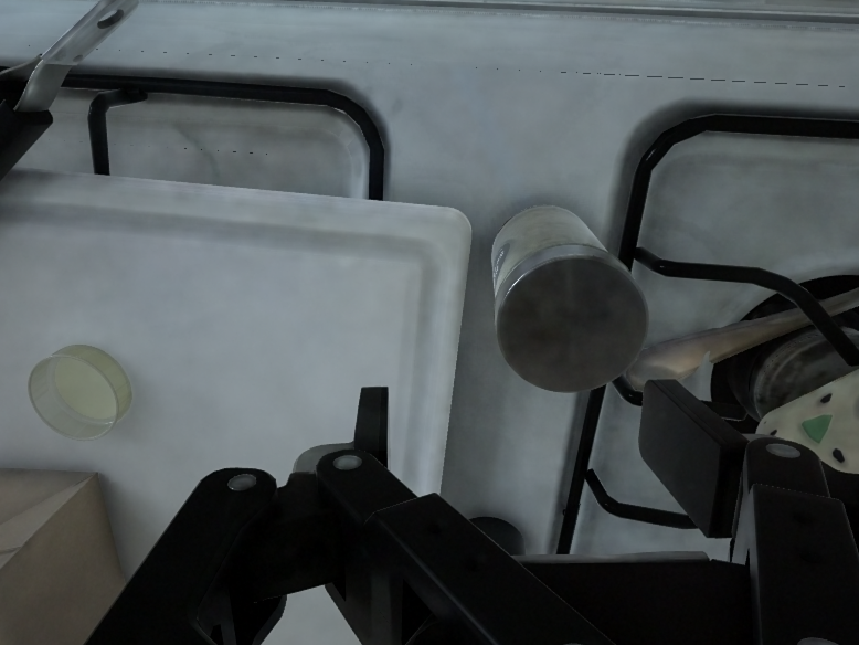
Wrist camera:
The remaining forward travel before the fingers are even with the stove grate @ column 116, row 88 is 13.6 cm.
Along where the gripper points, the separation between its tips and the shallow translucent container @ column 92, row 382 is 10.6 cm.
The Euclidean distance from the gripper fingertips to the spot at pixel column 51, row 482 is 23.6 cm.
To touch the spot at pixel column 54, row 560, the robot must shift its gripper 17.6 cm left, 10.5 cm down and 7.2 cm forward.
To bring the tool in line with the stove grate @ column 116, row 88, nudge it left.
With respect to the fingers, the spot at pixel column 34, row 439 is located on the left.
The distance between the lens and the spot at pixel column 34, row 439 is 29.4 cm.
The horizontal offset in the image from the tool tip to the shallow translucent container @ column 92, row 382 is 16.6 cm left.
